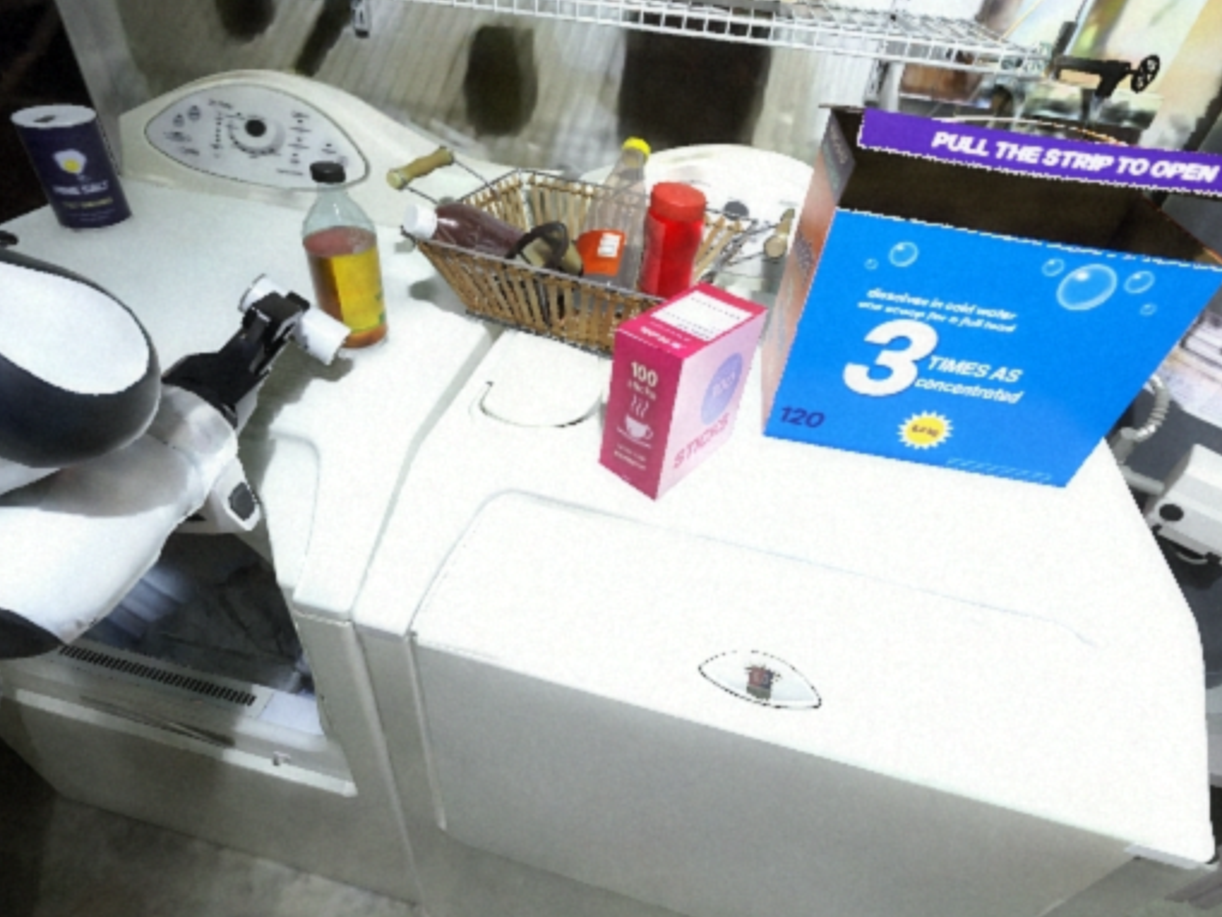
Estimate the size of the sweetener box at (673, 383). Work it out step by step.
Physical size ≈ 19.4 cm
Opposite edges: (641, 494), (703, 282)
Size in pixels = √((703 - 641)² + (494 - 282)²) = 221 px
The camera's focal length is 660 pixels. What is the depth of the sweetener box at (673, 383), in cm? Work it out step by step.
Distance from the camera = focal length · physical size / size in pixels = 660 · 19.4 / 221 = 57.9 cm
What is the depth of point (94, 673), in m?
0.874
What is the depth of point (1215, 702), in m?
1.033
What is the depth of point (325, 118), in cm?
94.0
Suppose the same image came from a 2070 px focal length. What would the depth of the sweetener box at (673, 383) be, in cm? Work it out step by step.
Distance from the camera = focal length · physical size / size in pixels = 2070 · 19.4 / 221 = 181.7 cm
